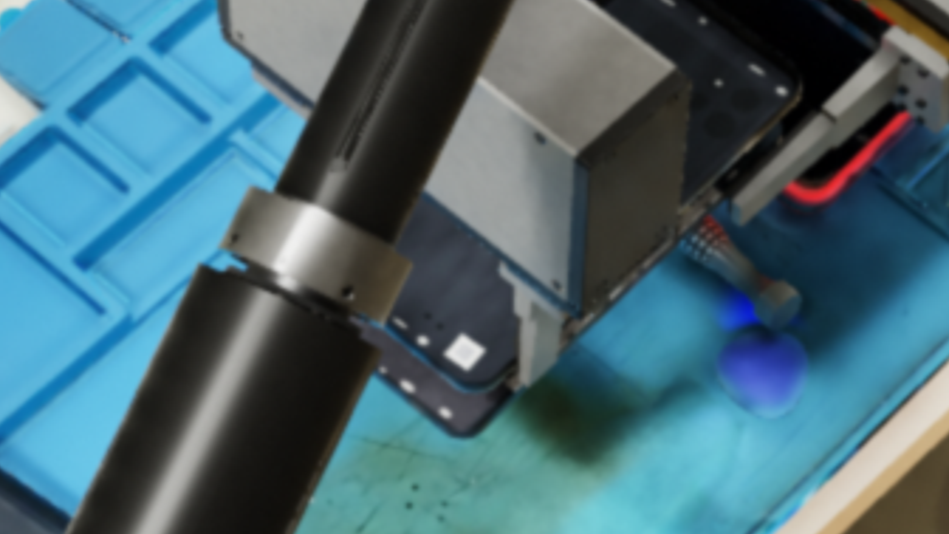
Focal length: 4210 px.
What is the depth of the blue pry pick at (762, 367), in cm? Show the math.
Physical size ≈ 3.4 cm
Endpoints: (734, 339), (799, 403)
Size in pixels = √((799 - 734)² + (403 - 339)²) = 91 px
Distance = focal length × physical size / size in pixels = 4210 × 3.4 / 91 = 157.3 cm
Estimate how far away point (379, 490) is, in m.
1.45
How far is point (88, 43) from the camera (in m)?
1.55
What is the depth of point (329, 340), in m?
1.07
